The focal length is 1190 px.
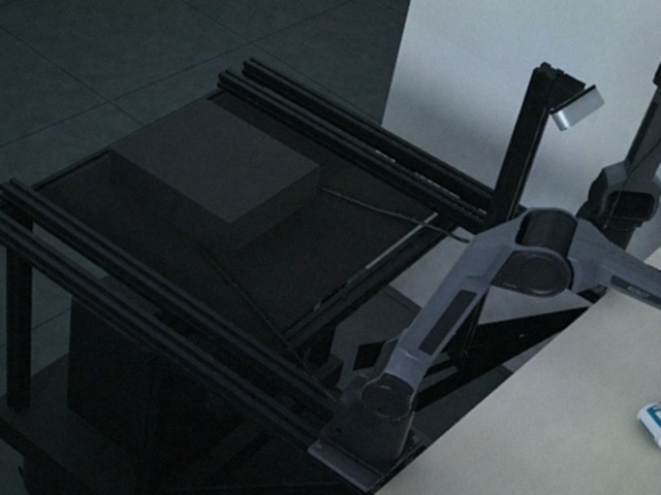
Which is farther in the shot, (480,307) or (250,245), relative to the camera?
(250,245)

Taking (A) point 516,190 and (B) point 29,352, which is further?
(B) point 29,352

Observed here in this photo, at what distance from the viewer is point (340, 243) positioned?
1.93 meters

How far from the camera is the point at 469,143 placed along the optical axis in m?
2.66

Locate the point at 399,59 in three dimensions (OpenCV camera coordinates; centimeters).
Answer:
(15.6, -42.9, 269.8)

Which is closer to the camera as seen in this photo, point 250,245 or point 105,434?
point 250,245

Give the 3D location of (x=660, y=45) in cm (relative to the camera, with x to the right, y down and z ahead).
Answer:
(62.5, -38.2, 224.6)

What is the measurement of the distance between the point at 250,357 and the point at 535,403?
41.8 cm

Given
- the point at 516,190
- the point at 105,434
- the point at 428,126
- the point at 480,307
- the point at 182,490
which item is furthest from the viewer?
the point at 428,126

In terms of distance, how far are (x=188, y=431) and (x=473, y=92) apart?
1.01 meters

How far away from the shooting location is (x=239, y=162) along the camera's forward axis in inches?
76.01

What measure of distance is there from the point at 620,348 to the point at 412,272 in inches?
44.92

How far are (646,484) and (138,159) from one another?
0.91m

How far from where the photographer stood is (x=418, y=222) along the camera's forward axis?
6.526 feet

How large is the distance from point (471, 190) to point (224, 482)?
71.0 cm

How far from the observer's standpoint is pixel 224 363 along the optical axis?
80.51 inches

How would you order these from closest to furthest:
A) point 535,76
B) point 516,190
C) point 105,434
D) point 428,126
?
point 535,76
point 516,190
point 105,434
point 428,126

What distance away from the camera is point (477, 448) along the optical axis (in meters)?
1.63

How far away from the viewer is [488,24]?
2.49 meters

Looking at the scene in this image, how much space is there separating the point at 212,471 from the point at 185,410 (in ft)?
0.64

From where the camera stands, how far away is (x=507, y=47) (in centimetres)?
248.4

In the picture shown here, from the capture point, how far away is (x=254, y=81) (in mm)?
2267

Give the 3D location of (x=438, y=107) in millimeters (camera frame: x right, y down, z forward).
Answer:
(244, -316, 2677)
